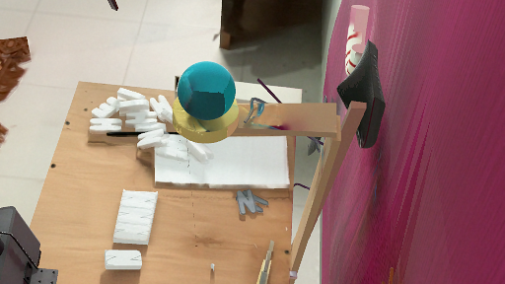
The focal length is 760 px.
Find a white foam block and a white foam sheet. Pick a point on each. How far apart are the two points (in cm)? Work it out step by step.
White foam block: pixel (131, 214), depth ≈ 141.3 cm
White foam sheet: pixel (259, 171), depth ≈ 150.8 cm
Difference across the image ≈ 25.2 cm
Depth difference = 150.8 − 141.3 = 9.5 cm
Distance = √(difference across the image² + depth difference²) = √(25.2² + 9.5²) = 26.9 cm
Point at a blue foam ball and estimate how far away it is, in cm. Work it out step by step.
Pixel: (199, 81)
Edges: (206, 61), (206, 120)
Size in pixels = 120 − 61 = 59 px
Physical size ≈ 8.3 cm
Distance = focal length × physical size ÷ size in pixels = 760 × 8.3 ÷ 59 = 106.9 cm
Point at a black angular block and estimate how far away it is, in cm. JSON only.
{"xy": [361, 78], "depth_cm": 126.3}
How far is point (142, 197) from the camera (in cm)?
144.1
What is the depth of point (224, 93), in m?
1.054
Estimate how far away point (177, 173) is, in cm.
148.9
